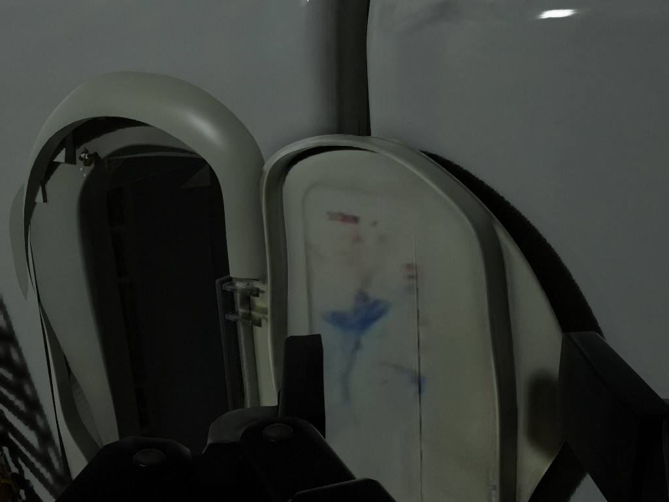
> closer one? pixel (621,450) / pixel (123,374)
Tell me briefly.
Pixel (621,450) is the nearer one.
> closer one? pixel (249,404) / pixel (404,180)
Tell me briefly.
Pixel (404,180) is the nearer one.
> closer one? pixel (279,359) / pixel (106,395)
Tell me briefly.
Pixel (279,359) is the nearer one.
